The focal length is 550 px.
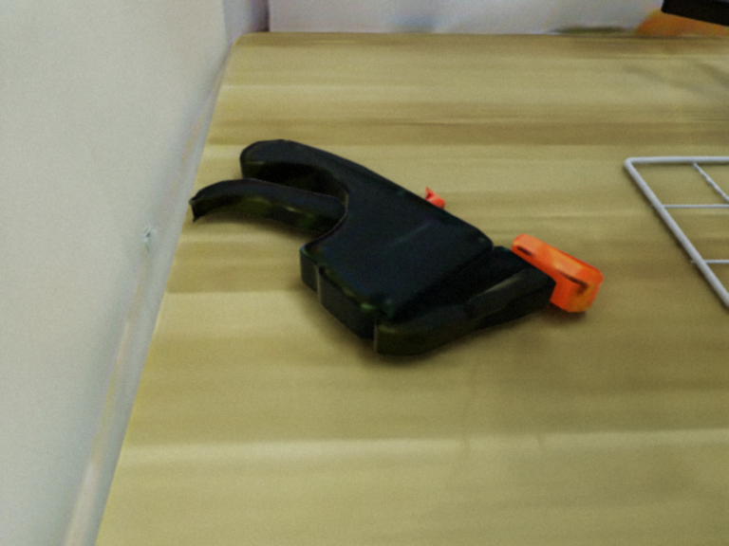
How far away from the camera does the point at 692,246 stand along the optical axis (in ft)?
0.959

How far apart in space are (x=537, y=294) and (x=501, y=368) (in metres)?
0.037

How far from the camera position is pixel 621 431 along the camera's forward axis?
21.4 cm

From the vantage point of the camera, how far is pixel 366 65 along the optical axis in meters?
0.465

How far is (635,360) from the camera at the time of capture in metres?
0.241

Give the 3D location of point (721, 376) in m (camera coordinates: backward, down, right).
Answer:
(-0.236, 0.045, 0.153)

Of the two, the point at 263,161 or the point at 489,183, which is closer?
the point at 263,161

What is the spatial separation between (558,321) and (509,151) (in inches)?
6.07

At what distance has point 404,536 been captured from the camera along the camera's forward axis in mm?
183

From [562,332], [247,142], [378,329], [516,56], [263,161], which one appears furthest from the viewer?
[516,56]

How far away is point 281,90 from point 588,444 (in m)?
0.334

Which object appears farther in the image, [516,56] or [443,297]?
[516,56]

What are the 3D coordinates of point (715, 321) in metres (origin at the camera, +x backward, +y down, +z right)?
(-0.259, 0.023, 0.165)

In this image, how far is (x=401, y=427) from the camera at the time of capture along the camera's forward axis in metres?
0.213

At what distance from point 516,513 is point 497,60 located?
0.405 m

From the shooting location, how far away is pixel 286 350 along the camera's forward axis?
0.239 m

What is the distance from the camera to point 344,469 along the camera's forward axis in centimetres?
19.9
